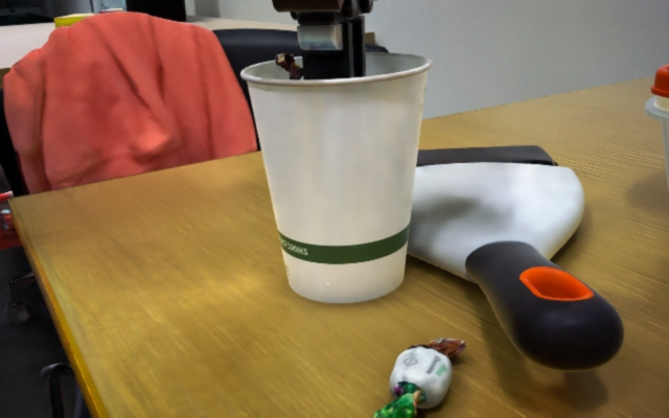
What is the direct line distance between point x=365, y=88 and the white paper cup at x=339, y=194 (millimeters)?
about 49 millimeters
Please tell me the depth of the white paper cup at x=339, y=194 as seen from the camera. [millimeters]
about 297 millimeters
Work out how far point x=341, y=139 is from the sweet at x=431, y=379. [millimeters]
about 106 millimeters
Compute the depth of the sweet at x=431, y=379 in camera coordinates. [millimeters]
about 237 millimeters
